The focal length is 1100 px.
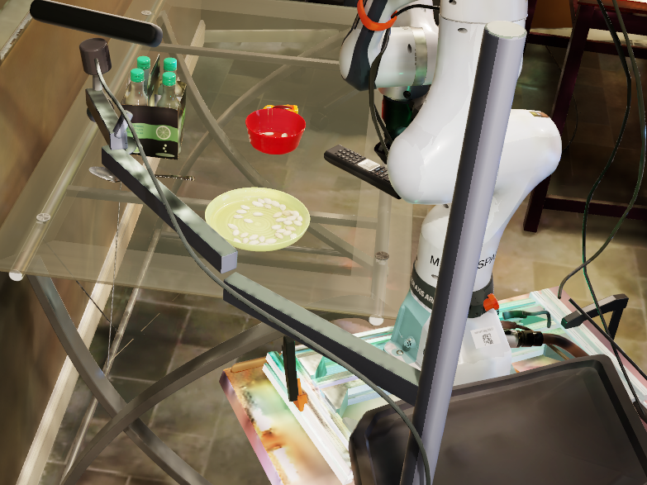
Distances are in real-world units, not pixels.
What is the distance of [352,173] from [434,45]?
392 mm

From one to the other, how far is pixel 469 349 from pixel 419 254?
15.4cm

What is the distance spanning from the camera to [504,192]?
1.518 metres

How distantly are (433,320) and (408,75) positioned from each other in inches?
32.93

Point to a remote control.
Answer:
[374,175]

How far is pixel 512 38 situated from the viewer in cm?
87.3

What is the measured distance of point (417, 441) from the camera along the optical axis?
111.3 cm

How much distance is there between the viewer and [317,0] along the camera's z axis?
11.997 feet

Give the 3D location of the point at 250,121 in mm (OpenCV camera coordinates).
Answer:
(-145, -240, 2197)

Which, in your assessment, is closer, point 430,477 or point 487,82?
point 487,82

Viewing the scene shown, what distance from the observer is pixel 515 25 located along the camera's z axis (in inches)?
35.14

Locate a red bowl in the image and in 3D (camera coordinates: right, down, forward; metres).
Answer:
(288,125), at (-0.070, -0.236, 2.226)

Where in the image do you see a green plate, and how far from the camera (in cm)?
(227, 204), 200.0 cm

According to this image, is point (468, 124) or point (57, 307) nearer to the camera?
point (468, 124)

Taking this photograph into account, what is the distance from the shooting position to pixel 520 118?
151.1cm

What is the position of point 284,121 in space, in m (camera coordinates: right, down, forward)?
(-0.078, -0.244, 2.227)

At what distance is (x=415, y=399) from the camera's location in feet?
3.651

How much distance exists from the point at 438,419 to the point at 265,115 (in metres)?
1.216

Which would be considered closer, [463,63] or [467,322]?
[463,63]

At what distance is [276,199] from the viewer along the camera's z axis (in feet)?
6.630
